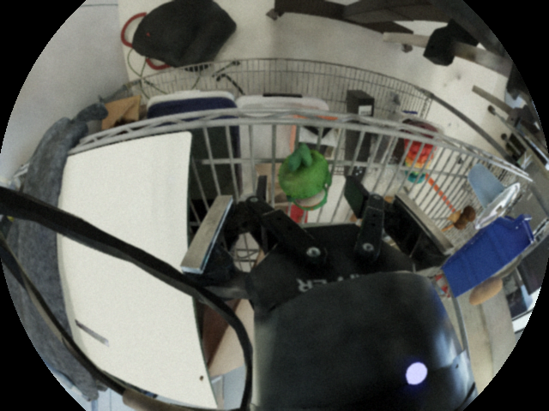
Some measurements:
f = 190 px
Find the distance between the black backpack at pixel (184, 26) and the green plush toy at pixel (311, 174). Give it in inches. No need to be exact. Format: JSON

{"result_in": 29}

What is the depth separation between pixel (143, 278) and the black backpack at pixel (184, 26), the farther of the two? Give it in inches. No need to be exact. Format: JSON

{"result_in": 11}

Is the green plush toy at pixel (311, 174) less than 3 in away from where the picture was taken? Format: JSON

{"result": false}

